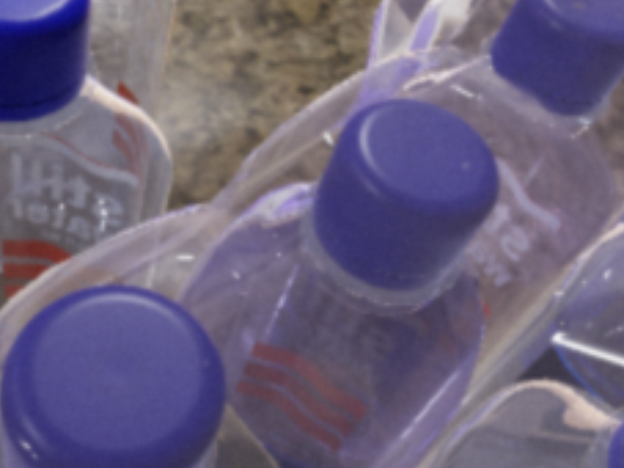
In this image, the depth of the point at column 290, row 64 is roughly 408 millimeters.
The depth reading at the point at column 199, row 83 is 385 millimeters.
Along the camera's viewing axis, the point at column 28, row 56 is 132 millimeters out.
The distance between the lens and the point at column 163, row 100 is 374 millimeters.
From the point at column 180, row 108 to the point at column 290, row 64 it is 66 millimeters.
